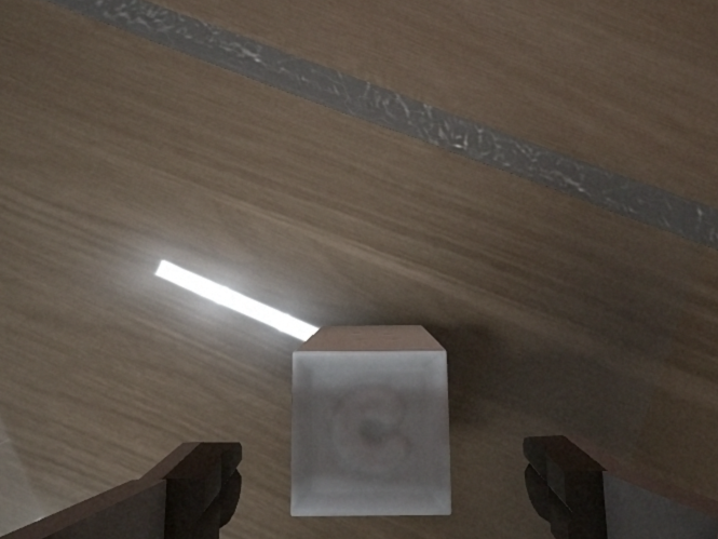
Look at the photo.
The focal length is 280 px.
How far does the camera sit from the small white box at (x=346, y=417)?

About 9.3 centimeters.

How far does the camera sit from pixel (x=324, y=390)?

About 9.6 centimeters.

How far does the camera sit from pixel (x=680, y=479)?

About 13.3 centimeters.

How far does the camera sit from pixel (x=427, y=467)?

About 9.3 centimeters.

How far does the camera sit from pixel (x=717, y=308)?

About 13.4 centimeters.

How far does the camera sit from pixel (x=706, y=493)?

About 13.2 centimeters.

